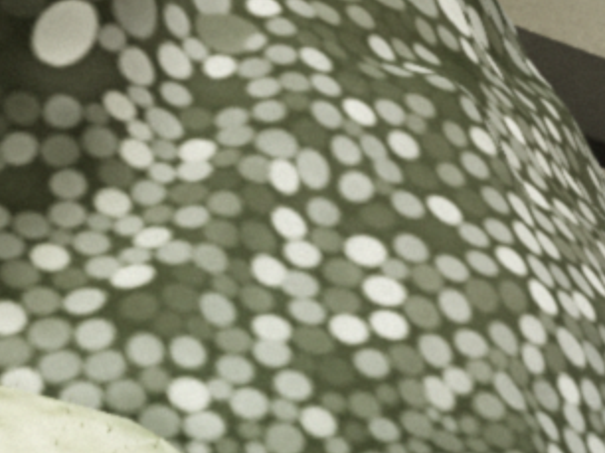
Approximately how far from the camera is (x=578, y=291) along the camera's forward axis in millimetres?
670

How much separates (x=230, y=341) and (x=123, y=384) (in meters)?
0.036

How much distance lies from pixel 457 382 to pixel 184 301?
84 millimetres

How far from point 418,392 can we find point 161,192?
0.329 feet

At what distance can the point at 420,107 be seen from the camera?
26.70 inches

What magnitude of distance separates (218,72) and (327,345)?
4.68 inches

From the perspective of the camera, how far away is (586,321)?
66.0 cm

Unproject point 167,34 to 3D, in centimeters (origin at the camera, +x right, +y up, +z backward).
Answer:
(-4.4, 6.2, -66.4)

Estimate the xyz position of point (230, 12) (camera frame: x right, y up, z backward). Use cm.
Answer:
(-2.4, 7.1, -68.3)

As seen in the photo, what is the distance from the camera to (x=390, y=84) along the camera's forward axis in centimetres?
68.3

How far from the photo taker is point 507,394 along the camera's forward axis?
0.603 meters

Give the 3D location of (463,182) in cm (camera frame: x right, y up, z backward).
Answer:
(5.2, 1.4, -66.5)

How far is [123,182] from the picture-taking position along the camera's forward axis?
0.619 meters

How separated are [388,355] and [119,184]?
0.098 m

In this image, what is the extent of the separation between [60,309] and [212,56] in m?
0.127

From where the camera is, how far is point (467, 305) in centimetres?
62.0

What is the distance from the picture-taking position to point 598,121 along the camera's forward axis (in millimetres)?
1440

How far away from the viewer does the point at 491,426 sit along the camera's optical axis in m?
0.591
